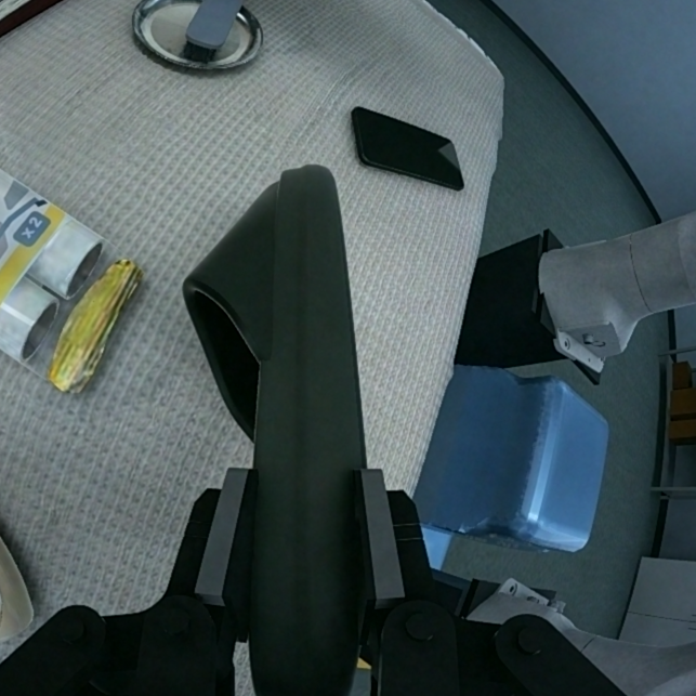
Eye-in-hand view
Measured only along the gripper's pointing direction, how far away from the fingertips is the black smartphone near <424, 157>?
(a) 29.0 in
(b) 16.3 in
(b)
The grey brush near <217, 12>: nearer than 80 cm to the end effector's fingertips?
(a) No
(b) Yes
(b)
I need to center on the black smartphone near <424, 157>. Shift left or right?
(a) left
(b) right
(b)
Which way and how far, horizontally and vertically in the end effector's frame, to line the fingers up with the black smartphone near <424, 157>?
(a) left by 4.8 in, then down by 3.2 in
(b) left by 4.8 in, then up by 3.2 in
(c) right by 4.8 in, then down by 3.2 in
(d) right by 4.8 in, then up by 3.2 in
(d)
